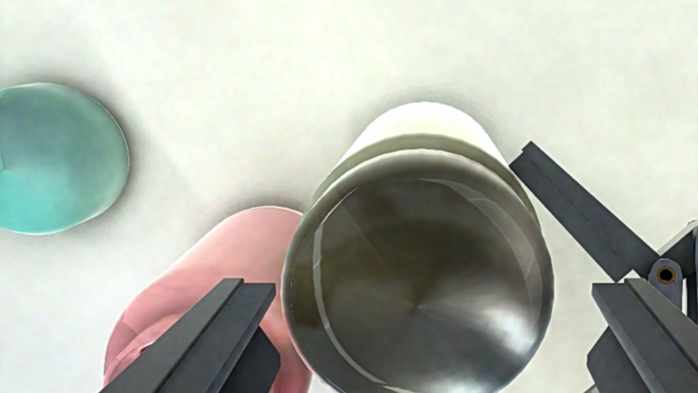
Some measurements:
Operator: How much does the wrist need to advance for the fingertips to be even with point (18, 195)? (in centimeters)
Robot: ~12.7 cm
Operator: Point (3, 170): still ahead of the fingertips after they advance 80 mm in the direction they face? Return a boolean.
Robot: true
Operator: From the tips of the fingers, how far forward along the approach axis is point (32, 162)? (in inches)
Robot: ~5.0 in
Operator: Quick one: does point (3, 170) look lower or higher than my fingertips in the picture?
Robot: higher
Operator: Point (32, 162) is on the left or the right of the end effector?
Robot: left
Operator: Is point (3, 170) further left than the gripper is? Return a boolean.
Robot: true
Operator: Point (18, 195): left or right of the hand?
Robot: left
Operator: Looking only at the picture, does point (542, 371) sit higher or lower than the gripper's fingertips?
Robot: lower
